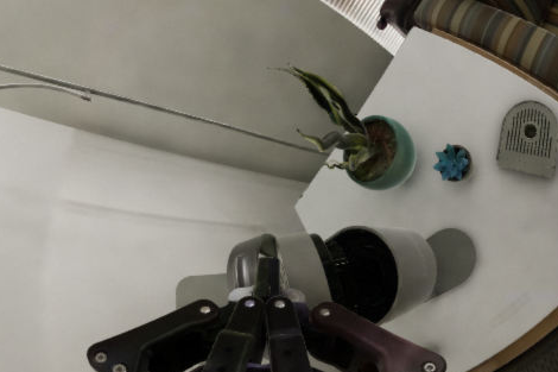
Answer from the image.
Which way and how far, horizontally and vertically, to line the fingers up with the small blue potted plant near (456, 159), in centimeters?
Right 28.8 cm, up 1.9 cm
Which way and how far, horizontally and vertically, to line the fingers up with the spot at pixel (322, 297), in centimeters?
Right 3.5 cm, down 3.3 cm
Which way and how far, horizontally and vertically, to line the fingers up with the spot at pixel (395, 313), in centimeters?
Right 10.9 cm, down 8.2 cm
